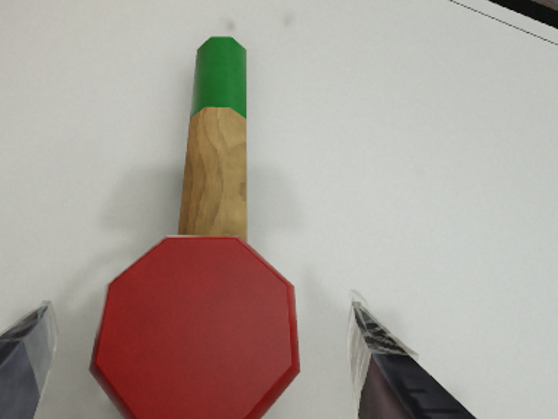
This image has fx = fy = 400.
the wooden toy located at (207, 212) observed depth = 122 mm
the mallet located at (171, 379) observed depth = 76 mm
point (244, 248) observed depth = 91 mm
